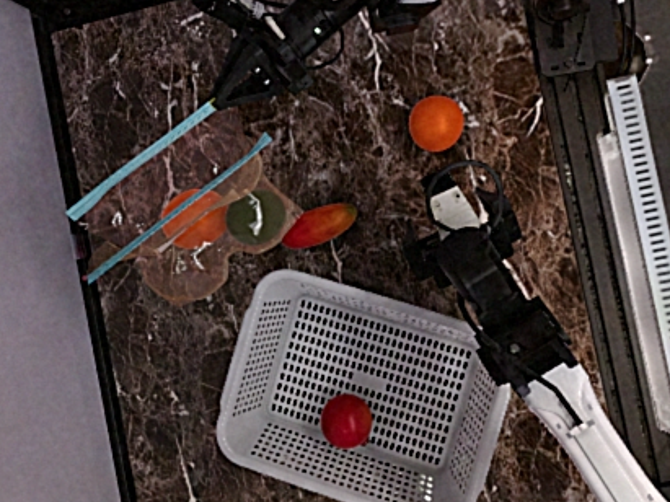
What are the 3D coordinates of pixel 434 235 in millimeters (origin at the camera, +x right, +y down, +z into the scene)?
(119, -19, 803)

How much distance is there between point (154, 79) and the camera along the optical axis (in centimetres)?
102.1

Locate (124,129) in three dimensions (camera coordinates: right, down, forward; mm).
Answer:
(-320, -185, 1032)

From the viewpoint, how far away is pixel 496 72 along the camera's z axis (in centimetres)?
94.2

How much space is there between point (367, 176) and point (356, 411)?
329 mm

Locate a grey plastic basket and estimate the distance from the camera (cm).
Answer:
(292, 287), 94.9 cm

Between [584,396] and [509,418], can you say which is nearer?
[584,396]

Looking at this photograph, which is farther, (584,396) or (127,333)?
(127,333)

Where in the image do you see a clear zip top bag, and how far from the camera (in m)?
(232,158), 0.818 m

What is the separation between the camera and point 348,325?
983mm

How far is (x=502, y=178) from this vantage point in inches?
37.28

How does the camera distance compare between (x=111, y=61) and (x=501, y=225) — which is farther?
(x=111, y=61)

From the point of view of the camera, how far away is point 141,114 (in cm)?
102.7

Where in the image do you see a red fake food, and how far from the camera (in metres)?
(344,413), 0.921 metres

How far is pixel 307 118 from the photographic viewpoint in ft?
3.239

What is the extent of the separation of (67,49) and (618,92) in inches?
32.23

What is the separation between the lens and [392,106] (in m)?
0.967

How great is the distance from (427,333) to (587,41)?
0.458 m

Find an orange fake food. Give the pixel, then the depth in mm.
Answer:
[427, 119], 888 mm

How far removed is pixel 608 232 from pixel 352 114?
397mm

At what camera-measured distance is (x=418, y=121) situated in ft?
2.940
